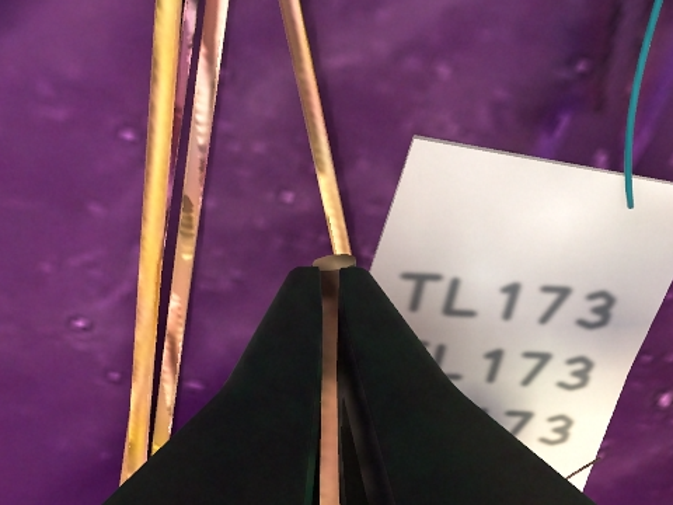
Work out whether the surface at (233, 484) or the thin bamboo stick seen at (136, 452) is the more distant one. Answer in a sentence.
Checking the surface at (233, 484) against the thin bamboo stick seen at (136, 452), the farther from the camera turns out to be the thin bamboo stick seen at (136, 452).

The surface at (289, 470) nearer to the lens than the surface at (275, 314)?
Yes

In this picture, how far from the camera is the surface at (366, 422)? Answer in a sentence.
In camera coordinates, the surface at (366, 422) has a depth of 8.6 cm.

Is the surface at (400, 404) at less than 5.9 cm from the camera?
No

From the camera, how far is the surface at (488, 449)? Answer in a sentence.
Judging by eye, the surface at (488, 449) is 7.7 cm from the camera.

